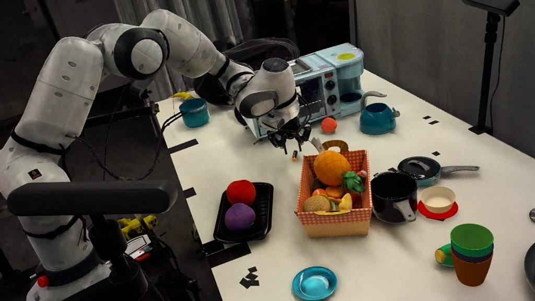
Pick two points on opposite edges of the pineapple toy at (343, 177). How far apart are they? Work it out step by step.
Real size ≈ 15.2 cm
Edges: (316, 157), (363, 192)
Apparent size = sqrt((363 - 316)^2 + (192 - 157)^2) = 59 px
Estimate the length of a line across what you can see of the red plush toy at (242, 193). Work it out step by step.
Real size ≈ 8.1 cm
Edges: (226, 193), (255, 193)
Apparent size = 255 - 226 = 29 px
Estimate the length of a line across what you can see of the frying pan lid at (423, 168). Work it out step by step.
Real size ≈ 11.0 cm
Edges: (398, 168), (440, 168)
Apparent size = 440 - 398 = 42 px
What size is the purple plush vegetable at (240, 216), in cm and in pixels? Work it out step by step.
Real size ≈ 7.7 cm
Edges: (229, 228), (250, 208)
Apparent size = sqrt((250 - 229)^2 + (228 - 208)^2) = 29 px
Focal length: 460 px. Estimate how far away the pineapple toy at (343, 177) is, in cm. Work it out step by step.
Distance = focal length * real size / apparent size = 460 * 15.2 / 59 = 118.5 cm
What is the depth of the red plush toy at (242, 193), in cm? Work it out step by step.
Distance = focal length * real size / apparent size = 460 * 8.1 / 29 = 128.5 cm
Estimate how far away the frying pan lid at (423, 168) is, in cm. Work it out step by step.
Distance = focal length * real size / apparent size = 460 * 11.0 / 42 = 120.5 cm
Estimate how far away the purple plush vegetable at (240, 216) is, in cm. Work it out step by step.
Distance = focal length * real size / apparent size = 460 * 7.7 / 29 = 122.1 cm
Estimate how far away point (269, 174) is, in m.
1.45
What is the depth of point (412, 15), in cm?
215.8
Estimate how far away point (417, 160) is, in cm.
129.3
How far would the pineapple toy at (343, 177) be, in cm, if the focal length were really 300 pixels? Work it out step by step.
Distance = focal length * real size / apparent size = 300 * 15.2 / 59 = 77.3 cm
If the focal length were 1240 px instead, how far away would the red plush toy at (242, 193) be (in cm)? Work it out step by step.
Distance = focal length * real size / apparent size = 1240 * 8.1 / 29 = 346.3 cm
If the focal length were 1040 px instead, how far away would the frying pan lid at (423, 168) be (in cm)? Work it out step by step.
Distance = focal length * real size / apparent size = 1040 * 11.0 / 42 = 272.4 cm
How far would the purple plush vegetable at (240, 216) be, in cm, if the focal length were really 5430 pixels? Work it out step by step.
Distance = focal length * real size / apparent size = 5430 * 7.7 / 29 = 1441.8 cm
